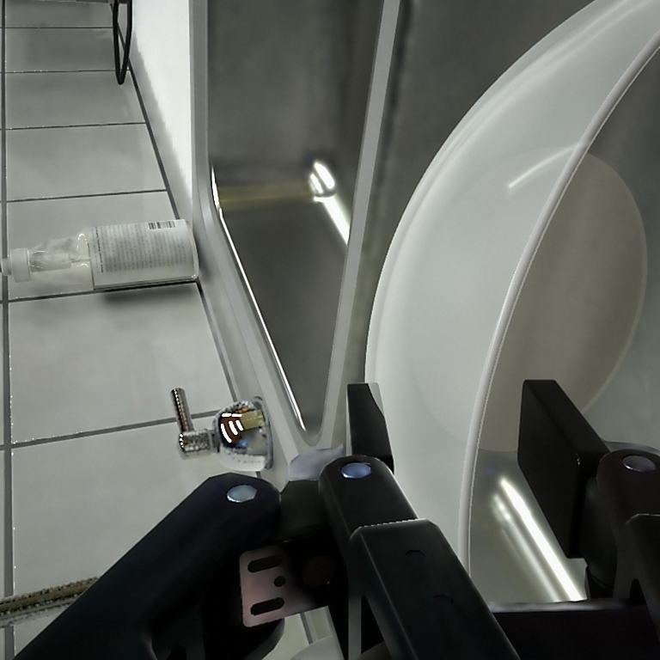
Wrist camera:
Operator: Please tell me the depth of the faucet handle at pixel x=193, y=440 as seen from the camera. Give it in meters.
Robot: Its depth is about 0.553 meters.
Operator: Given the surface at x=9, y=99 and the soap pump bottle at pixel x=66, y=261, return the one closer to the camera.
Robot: The soap pump bottle at pixel x=66, y=261.
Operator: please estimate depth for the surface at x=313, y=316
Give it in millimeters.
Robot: It's about 597 millimeters away.
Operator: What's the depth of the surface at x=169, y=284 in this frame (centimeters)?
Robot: 83.3 centimeters.
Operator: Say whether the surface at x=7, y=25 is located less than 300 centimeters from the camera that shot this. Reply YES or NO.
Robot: YES.
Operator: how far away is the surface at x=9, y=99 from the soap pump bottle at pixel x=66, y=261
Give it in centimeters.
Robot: Estimated: 52.7 centimeters.
